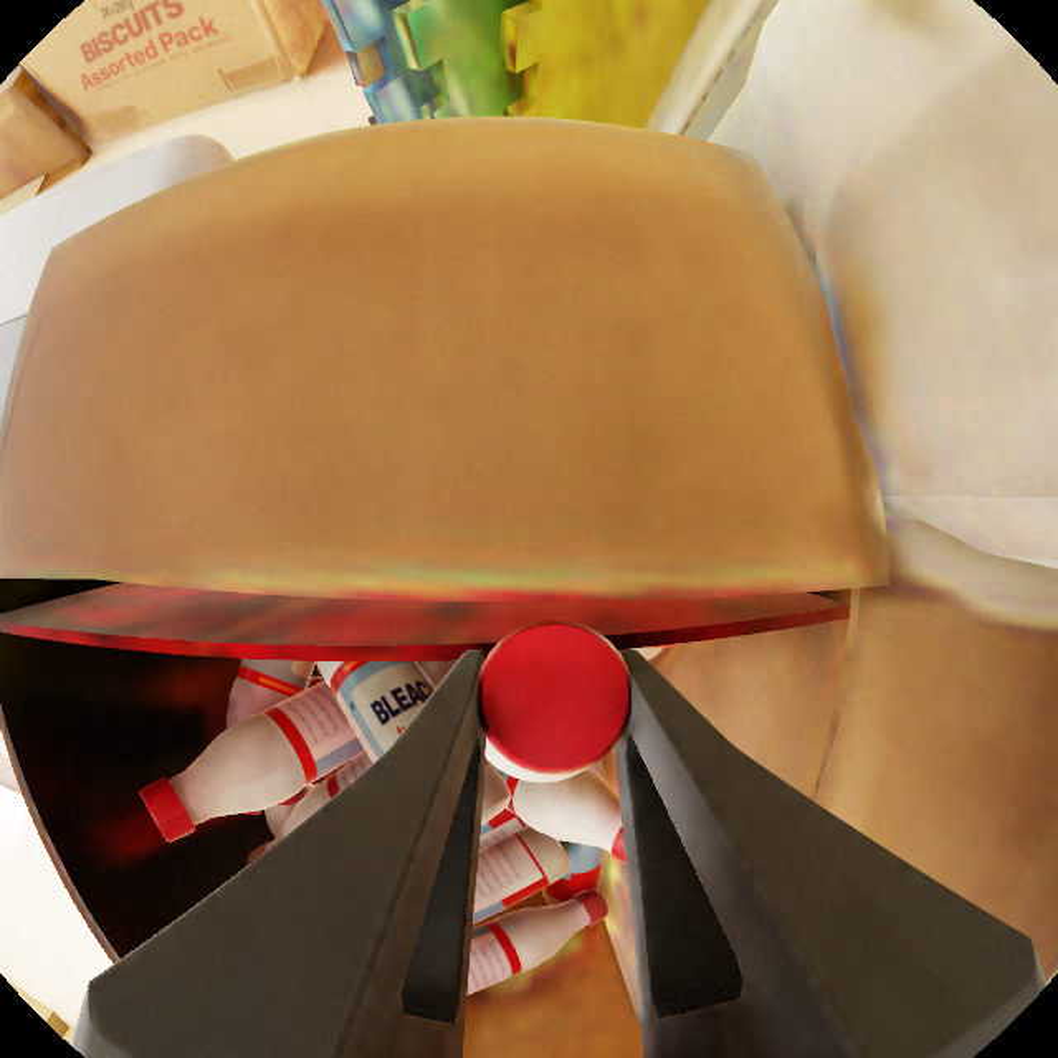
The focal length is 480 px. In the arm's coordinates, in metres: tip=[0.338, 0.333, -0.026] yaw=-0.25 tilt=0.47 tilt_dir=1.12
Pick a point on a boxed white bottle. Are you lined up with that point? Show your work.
Boxed white bottle: pixel (247, 769)
Going straight down, the gripper lands at: (544, 660)
Offset right in the picture ~ -0.110 m
Offset up in the picture ~ -0.072 m
Picture right, in the arm's axes = (cos(yaw), sin(yaw)) = (cos(-0.25), sin(-0.25)) = (0.969, -0.247)
Picture up, in the arm's axes = (-sin(yaw), cos(yaw)) = (0.247, 0.969)
Move = offset right * picture right + offset up * picture up = -0.110 * (0.969, -0.247) + (-0.072) * (0.247, 0.969) = (-0.124, -0.043) m
Goal = tip + move = (0.338, 0.333) + (-0.124, -0.043) = (0.214, 0.290) m
Length of the move = sqrt((-0.124)**2 + (-0.043)**2) = 0.131 m
Lined up (within 0.02 m)? 0.131 >= 0.02, so no
